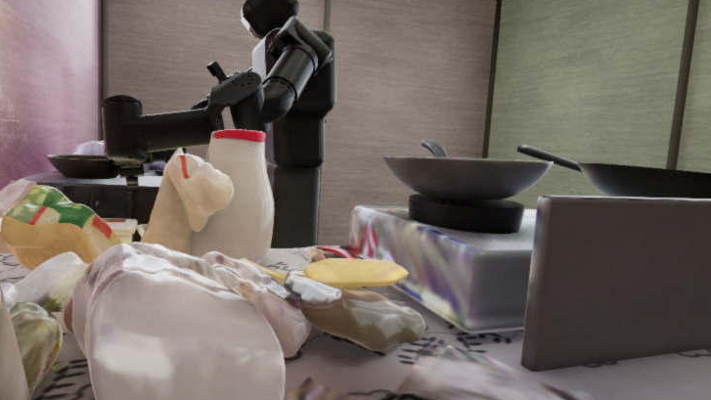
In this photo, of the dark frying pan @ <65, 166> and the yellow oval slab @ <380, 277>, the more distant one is the dark frying pan.
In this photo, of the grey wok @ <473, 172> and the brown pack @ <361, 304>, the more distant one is the grey wok.
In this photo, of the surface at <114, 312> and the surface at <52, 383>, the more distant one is the surface at <52, 383>.
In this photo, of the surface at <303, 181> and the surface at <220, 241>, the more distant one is the surface at <303, 181>.
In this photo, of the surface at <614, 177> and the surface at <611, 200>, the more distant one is the surface at <614, 177>.
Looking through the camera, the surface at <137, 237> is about 143.1 cm away.
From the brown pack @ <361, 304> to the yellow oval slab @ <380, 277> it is 9.6 cm.
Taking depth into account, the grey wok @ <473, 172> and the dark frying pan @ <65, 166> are 129.1 cm apart.
